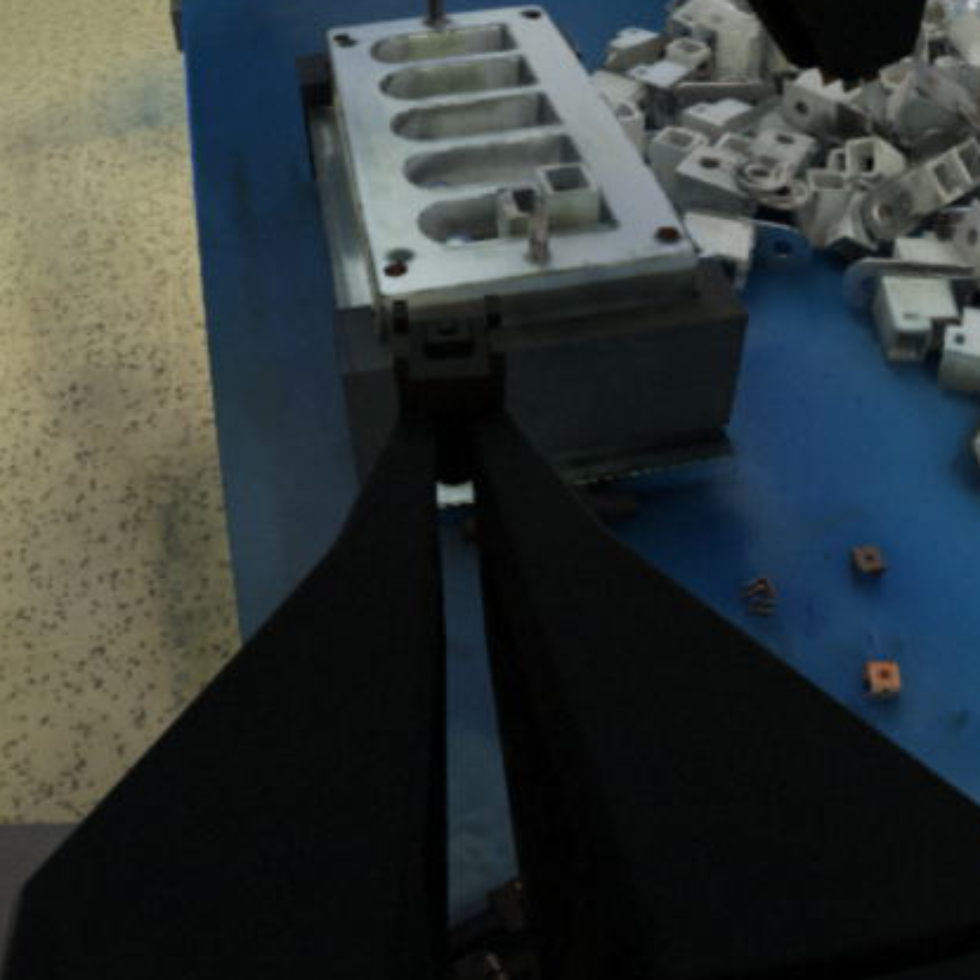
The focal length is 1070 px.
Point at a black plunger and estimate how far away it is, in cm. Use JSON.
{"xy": [442, 355], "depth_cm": 10.2}
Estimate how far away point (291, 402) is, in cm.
31.3
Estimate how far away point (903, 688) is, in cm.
22.4
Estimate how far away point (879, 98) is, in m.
0.363
